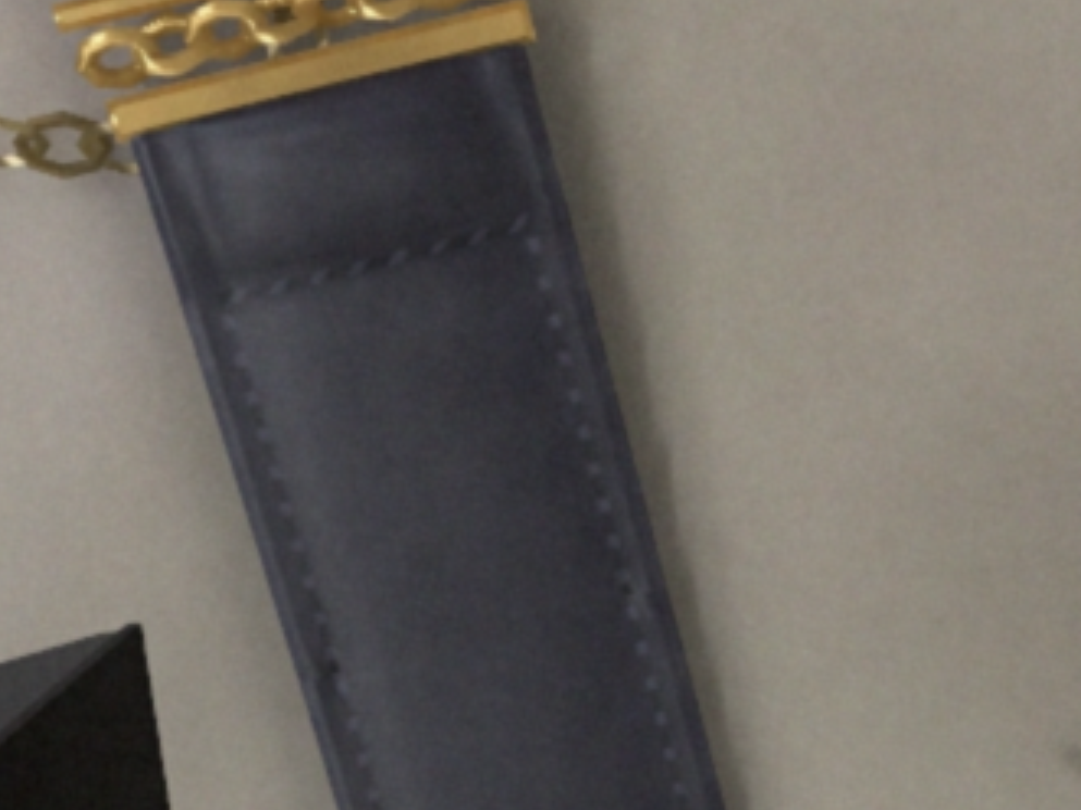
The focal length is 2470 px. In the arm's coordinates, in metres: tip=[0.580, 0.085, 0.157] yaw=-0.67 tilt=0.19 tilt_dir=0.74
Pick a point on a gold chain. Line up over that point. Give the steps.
Gold chain: pixel (24, 138)
Spot straight below the gripper: (677, 402)
Error right in the image ≈ -0.053 m
Error up in the image ≈ 0.027 m
Image right, in the arm's axes = (cos(yaw), sin(yaw)) = (cos(-0.67), sin(-0.67)) = (0.784, -0.621)
Image up, in the arm's axes = (-sin(yaw), cos(yaw)) = (0.621, 0.784)
Move = error right · image right + error up · image up = -0.053 · (0.784, -0.621) + 0.027 · (0.621, 0.784) = (-0.025, 0.054) m
Target = tip + move = (0.580, 0.085) + (-0.025, 0.054) = (0.555, 0.139) m
Distance to move = √((-0.025)² + 0.054²) = 0.060 m
Lined up already (within 0.02 m)? 0.060 ≥ 0.02, so no
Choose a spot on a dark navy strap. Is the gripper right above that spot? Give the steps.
Dark navy strap: pixel (338, 302)
Spot straight below the gripper: (677, 402)
Error right in the image ≈ -0.028 m
Error up in the image ≈ 0.012 m
Image right, in the arm's axes = (cos(yaw), sin(yaw)) = (cos(-0.67), sin(-0.67)) = (0.784, -0.621)
Image up, in the arm's axes = (-sin(yaw), cos(yaw)) = (0.621, 0.784)
Move = error right · image right + error up · image up = -0.028 · (0.784, -0.621) + 0.012 · (0.621, 0.784) = (-0.015, 0.027) m
Target = tip + move = (0.580, 0.085) + (-0.015, 0.027) = (0.565, 0.112) m
Distance to move = √((-0.015)² + 0.027²) = 0.031 m
Lined up (within 0.02 m)? 0.031 ≥ 0.02, so no
